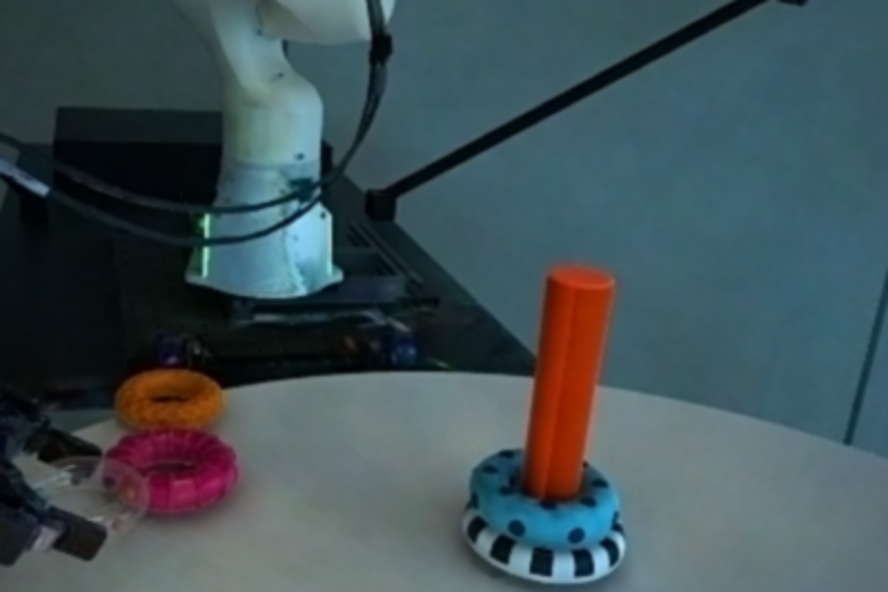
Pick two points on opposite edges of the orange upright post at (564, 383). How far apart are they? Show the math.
Physical size ≈ 3.8 cm
Opposite edges: (534, 379), (596, 388)
Apparent size = √((596 − 534)² + (388 − 379)²) = 63 px
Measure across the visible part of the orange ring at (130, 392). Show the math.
Physical size ≈ 8.7 cm
Opposite edges: (115, 399), (224, 399)
Apparent size = 224 − 115 = 109 px
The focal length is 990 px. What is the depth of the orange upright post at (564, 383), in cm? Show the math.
Depth = focal length × physical size ÷ apparent size = 990 × 3.8 ÷ 63 = 59.7 cm
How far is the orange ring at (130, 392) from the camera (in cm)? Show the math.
Depth = focal length × physical size ÷ apparent size = 990 × 8.7 ÷ 109 = 79.0 cm
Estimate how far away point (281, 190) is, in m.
1.084
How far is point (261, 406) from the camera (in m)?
0.845
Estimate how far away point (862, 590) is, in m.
0.642
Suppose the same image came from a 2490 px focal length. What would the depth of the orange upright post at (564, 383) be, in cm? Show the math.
Depth = focal length × physical size ÷ apparent size = 2490 × 3.8 ÷ 63 = 150.2 cm
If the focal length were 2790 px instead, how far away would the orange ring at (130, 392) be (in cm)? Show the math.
Depth = focal length × physical size ÷ apparent size = 2790 × 8.7 ÷ 109 = 222.7 cm
